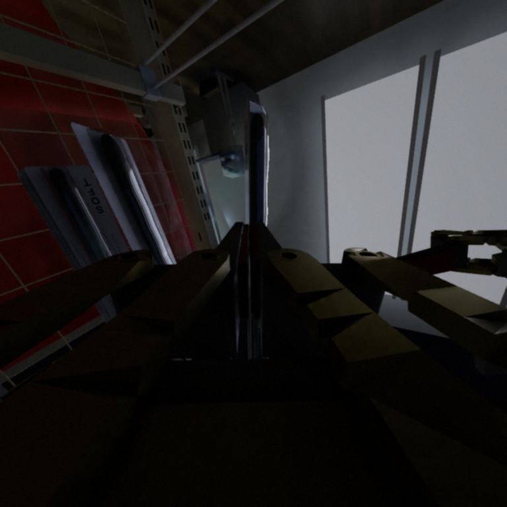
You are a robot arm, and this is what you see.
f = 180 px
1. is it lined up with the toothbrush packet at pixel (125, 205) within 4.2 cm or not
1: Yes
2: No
2: No
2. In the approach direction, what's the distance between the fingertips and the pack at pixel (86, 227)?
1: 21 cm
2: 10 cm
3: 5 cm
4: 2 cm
2: 10 cm
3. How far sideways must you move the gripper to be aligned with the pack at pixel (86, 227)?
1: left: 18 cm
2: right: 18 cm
1: left: 18 cm
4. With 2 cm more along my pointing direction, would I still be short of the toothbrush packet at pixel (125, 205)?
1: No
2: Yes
2: Yes
